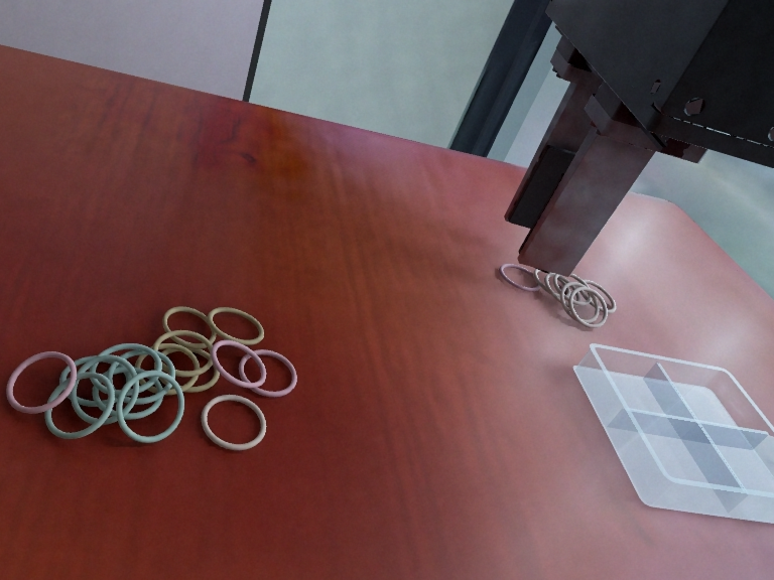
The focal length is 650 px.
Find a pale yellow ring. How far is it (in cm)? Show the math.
Position in the image: (227, 309)
Opposite edges: (207, 317), (263, 334)
Size in the image = √((263 − 207)² + (334 − 317)²) = 59 px
Actual size ≈ 2.1 cm
Depth = focal length × actual size ÷ size in the image = 650 × 2.1 ÷ 59 = 23.1 cm
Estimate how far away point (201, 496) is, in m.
0.17
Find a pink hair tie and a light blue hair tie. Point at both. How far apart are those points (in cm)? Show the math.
Pink hair tie: pixel (212, 351), depth ≈ 20.5 cm
Light blue hair tie: pixel (179, 391), depth ≈ 18.9 cm
Difference in the image plane ≈ 1.2 cm
Depth difference = 20.5 − 18.9 = 1.6 cm
Distance = √(difference in the image plane² + depth difference²) = √(1.2² + 1.6²) = 2.0 cm
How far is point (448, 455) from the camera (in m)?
0.21
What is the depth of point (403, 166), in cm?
38.4
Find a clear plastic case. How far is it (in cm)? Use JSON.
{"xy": [696, 427], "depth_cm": 24.0}
